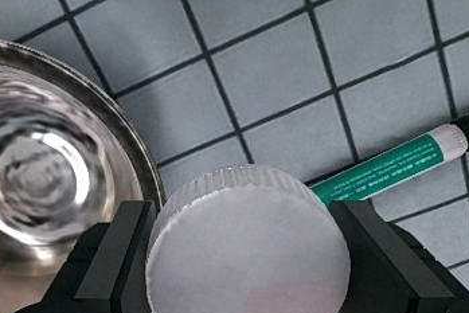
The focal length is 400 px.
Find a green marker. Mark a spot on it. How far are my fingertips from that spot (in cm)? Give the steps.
Where the fingertips would meet: pixel (242, 249), depth ~ 9.0 cm
Green marker: pixel (454, 141), depth ~ 17.7 cm
Ahead = object depth - fingertip depth = 17.7 - 9.0 = 8.7 cm
Right of the fingertips ~ 10.2 cm
Down from the fingertips ~ -3.3 cm
Straight-line distance = sqrt(ahead**2 + right**2 + down**2) = sqrt(8.7**2 + 10.2**2 + (-3.3)**2) = 13.8 cm
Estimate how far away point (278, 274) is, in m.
0.078
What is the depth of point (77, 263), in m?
0.071
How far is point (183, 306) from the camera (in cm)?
8.1
